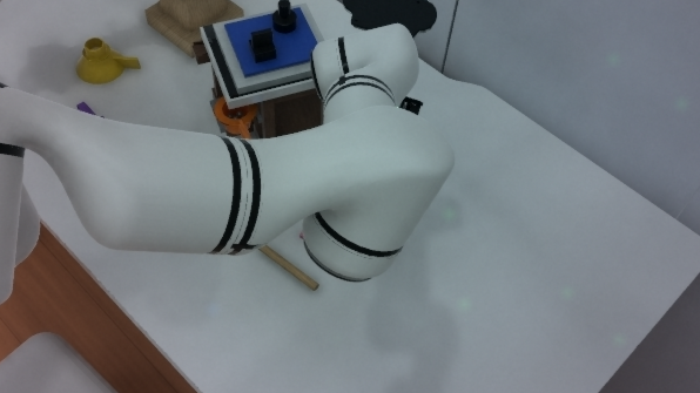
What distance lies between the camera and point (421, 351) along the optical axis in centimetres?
92.5

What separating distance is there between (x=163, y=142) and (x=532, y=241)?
2.289 feet

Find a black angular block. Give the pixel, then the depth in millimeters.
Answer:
(257, 49), 964 millimeters

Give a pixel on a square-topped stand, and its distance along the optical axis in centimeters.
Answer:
[213,7], 116.8 centimeters

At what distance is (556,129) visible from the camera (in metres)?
1.114

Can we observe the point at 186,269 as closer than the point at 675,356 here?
Yes

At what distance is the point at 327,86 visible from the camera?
2.185 ft

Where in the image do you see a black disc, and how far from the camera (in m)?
(284, 21), 0.995 m

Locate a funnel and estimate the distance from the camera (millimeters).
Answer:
(105, 68), 1131 millimeters

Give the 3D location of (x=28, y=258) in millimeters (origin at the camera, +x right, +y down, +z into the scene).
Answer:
(-749, 145, 1800)

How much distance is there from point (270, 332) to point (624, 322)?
42.7 centimetres

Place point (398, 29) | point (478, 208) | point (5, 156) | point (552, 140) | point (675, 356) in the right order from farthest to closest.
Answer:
point (675, 356), point (552, 140), point (478, 208), point (398, 29), point (5, 156)

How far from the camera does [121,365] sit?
1.666 metres

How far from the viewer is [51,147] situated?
38.5 cm

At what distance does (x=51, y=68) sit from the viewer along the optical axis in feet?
3.773

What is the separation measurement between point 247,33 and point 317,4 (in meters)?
0.283

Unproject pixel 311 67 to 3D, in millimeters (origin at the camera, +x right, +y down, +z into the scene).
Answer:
(-33, -111, 670)

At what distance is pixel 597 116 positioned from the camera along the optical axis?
3.426ft

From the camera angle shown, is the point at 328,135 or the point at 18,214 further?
the point at 328,135

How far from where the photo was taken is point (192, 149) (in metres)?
0.420
